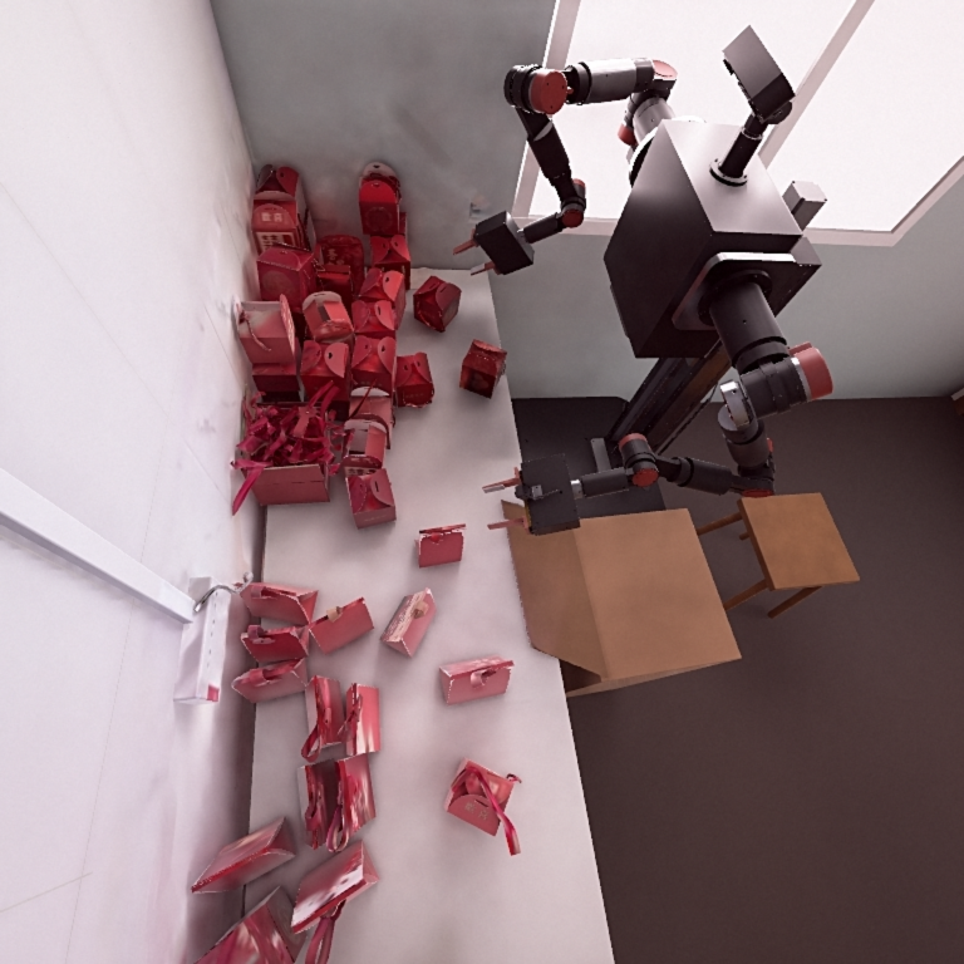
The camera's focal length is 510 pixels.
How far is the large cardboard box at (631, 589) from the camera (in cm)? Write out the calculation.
True size ~ 36.8 cm
Opposite edges: (614, 515), (653, 678)
Apparent size = sqrt((653 - 614)**2 + (678 - 515)**2) = 168 px
Distance = focal length * true size / apparent size = 510 * 36.8 / 168 = 111.7 cm
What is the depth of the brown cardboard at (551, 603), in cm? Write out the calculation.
True size ~ 15.5 cm
Opposite edges: (522, 610), (588, 595)
Apparent size = sqrt((588 - 522)**2 + (610 - 595)**2) = 68 px
Distance = focal length * true size / apparent size = 510 * 15.5 / 68 = 116.2 cm
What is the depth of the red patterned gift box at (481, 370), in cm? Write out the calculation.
True size ~ 12.8 cm
Opposite edges: (473, 392), (491, 345)
Apparent size = sqrt((491 - 473)**2 + (392 - 345)**2) = 50 px
Distance = focal length * true size / apparent size = 510 * 12.8 / 50 = 130.6 cm
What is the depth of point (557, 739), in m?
0.997
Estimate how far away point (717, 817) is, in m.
1.637
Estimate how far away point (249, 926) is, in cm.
67.1
